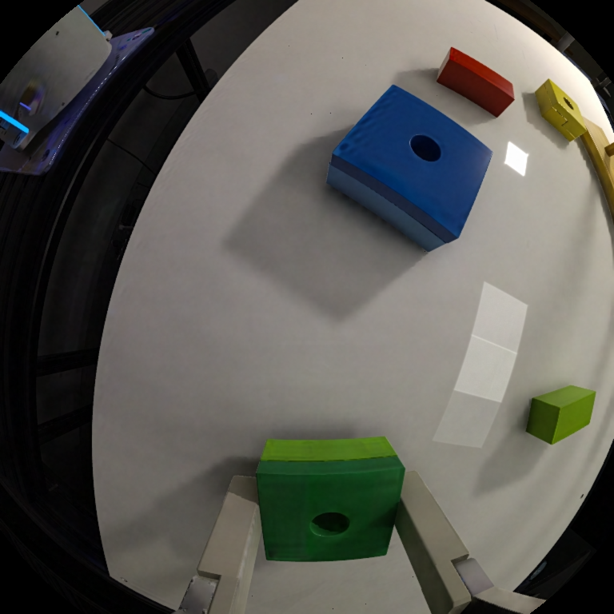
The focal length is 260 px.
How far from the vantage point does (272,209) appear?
0.132m

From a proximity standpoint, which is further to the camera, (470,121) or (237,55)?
(237,55)

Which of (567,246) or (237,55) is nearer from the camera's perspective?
(567,246)

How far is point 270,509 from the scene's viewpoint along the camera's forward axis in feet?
0.278

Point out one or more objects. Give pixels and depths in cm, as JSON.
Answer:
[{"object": "red block", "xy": [460, 81], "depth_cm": 12.3}, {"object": "light green block", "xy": [290, 451], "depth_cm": 10.4}, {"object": "blue square block", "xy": [393, 161], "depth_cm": 10.2}, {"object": "dark green square block", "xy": [345, 522], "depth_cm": 8.9}]

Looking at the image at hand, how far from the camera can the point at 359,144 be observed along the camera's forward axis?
0.336 ft

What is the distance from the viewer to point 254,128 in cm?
13.4

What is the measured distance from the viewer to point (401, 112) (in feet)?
0.339

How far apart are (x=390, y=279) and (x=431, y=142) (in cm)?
7.8

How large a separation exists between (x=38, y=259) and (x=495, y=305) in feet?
1.305

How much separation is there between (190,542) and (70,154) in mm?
357

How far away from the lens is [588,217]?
13.6 cm

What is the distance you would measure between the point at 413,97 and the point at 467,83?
8.8cm

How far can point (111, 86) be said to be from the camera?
0.146 meters

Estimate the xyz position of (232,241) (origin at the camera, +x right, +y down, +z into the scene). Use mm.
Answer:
(-40, -35, 131)

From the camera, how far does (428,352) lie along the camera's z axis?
13.1 centimetres

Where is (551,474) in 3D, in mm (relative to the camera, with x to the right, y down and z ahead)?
(227, 156, 129)

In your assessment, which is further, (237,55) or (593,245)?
(237,55)
